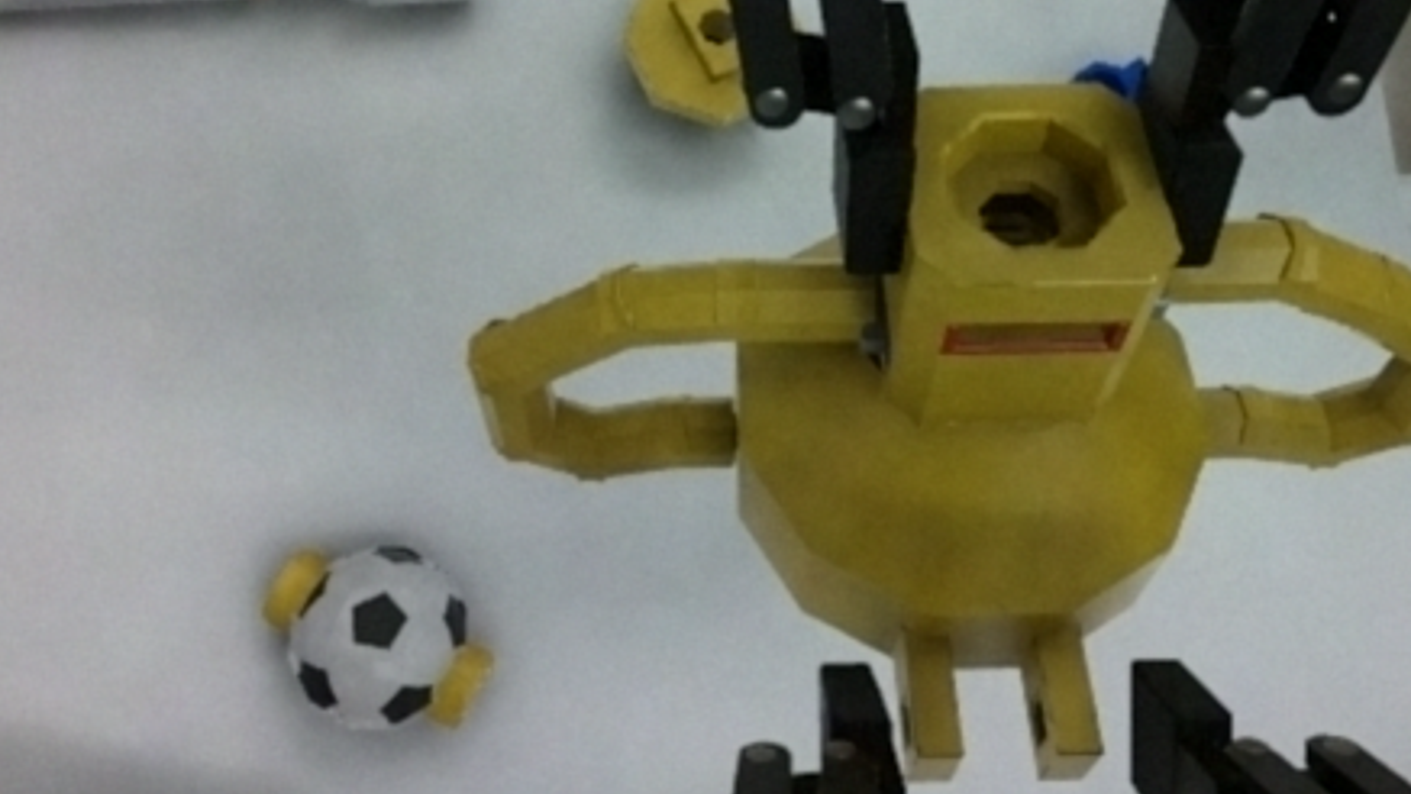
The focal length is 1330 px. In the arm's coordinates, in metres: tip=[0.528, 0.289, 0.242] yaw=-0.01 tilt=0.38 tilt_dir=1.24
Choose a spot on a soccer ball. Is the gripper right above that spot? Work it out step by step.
Soccer ball: pixel (363, 666)
Going straight down, the gripper lands at: (780, 683)
Gap right in the image ~ -0.104 m
Gap up in the image ~ 0.007 m
Image right, in the arm's axes = (cos(yaw), sin(yaw)) = (cos(-0.01), sin(-0.01)) = (1.000, -0.010)
Image up, in the arm's axes = (-sin(yaw), cos(yaw)) = (0.010, 1.000)
Move = gap right * image right + gap up * image up = -0.104 * (1.000, -0.010) + 0.007 * (0.010, 1.000) = (-0.104, 0.008) m
New position = tip + move = (0.528, 0.289) + (-0.104, 0.008) = (0.424, 0.297) m
Length of the move = sqrt((-0.104)**2 + 0.008**2) = 0.104 m
Lined up (within 0.02 m)? 0.104 >= 0.02, so no
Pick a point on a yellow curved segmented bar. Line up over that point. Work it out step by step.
Yellow curved segmented bar: pixel (1360, 417)
Going straight down, the gripper lands at: (780, 683)
Gap right in the image ~ 0.066 m
Gap up in the image ~ 0.044 m
Image right, in the arm's axes = (cos(yaw), sin(yaw)) = (cos(-0.01), sin(-0.01)) = (1.000, -0.010)
Image up, in the arm's axes = (-sin(yaw), cos(yaw)) = (0.010, 1.000)
Move = gap right * image right + gap up * image up = 0.066 * (1.000, -0.010) + 0.044 * (0.010, 1.000) = (0.066, 0.043) m
New position = tip + move = (0.528, 0.289) + (0.066, 0.043) = (0.594, 0.332) m
Length of the move = sqrt(0.066**2 + 0.043**2) = 0.079 m
Already lined up (within 0.02 m)? 0.079 >= 0.02, so no
